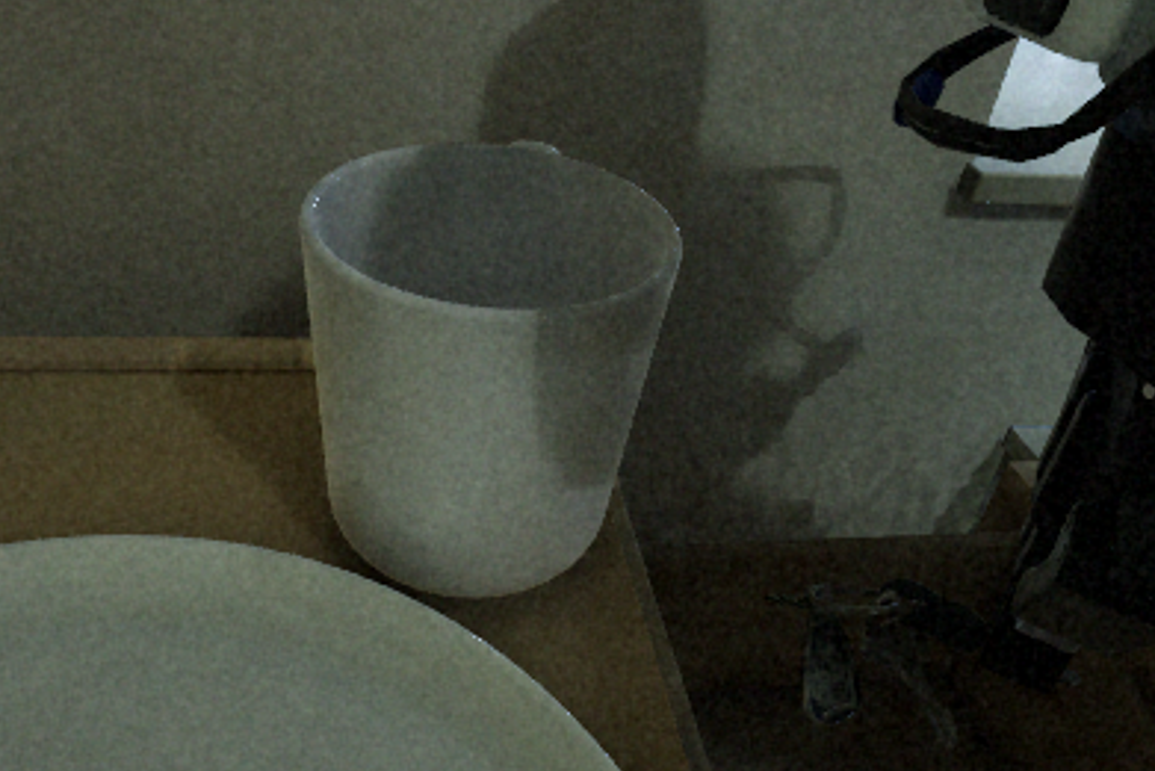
From this photo, how wide is the white mug (centimetres)? Just the number.
8.2
depth of the keys
I need it in centimetres. Just the number.
30.8
The white mug: how long (centimetres)? Just the number.
12.3
